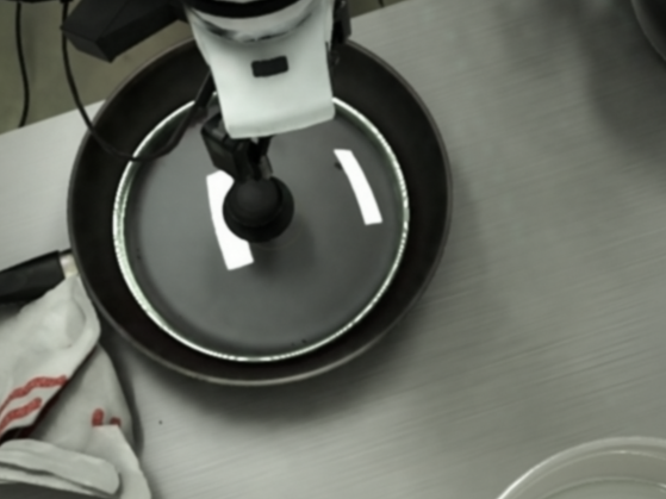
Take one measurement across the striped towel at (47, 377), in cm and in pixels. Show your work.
True span ≈ 15.8 cm
Endpoints: (39, 484), (54, 288)
Span in the image = √((54 - 39)² + (484 - 288)²) = 197 px
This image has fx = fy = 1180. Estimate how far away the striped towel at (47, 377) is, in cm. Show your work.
Distance = focal length · true span / span in the image = 1180 · 15.8 / 197 = 94.6 cm
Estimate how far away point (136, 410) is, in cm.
96.8
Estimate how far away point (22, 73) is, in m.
2.105
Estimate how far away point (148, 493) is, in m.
0.888
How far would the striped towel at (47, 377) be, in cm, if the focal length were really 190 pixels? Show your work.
Distance = focal length · true span / span in the image = 190 · 15.8 / 197 = 15.2 cm
